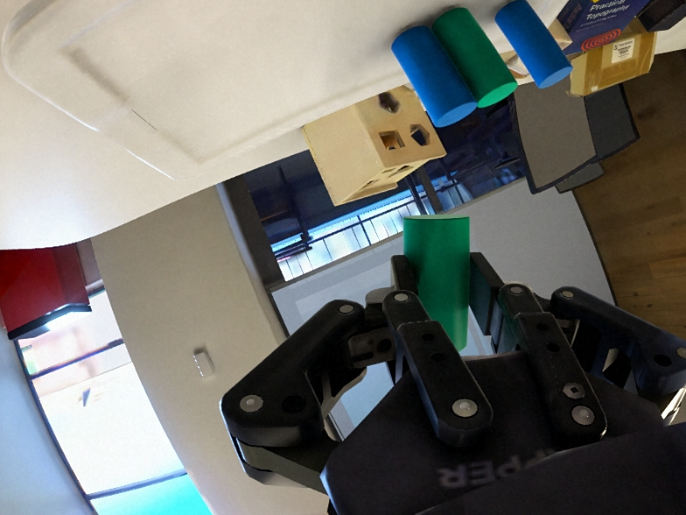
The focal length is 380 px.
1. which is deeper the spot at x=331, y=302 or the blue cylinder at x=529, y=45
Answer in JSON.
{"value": "blue cylinder at x=529, y=45"}
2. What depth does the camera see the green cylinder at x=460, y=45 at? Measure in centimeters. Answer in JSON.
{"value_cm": 19.2}
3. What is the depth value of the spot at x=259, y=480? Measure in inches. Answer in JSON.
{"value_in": 3.4}
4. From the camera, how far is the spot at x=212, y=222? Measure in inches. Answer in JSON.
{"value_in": 65.7}
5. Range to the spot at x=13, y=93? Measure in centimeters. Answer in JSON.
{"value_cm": 21.5}
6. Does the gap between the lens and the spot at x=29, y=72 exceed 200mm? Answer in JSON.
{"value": false}
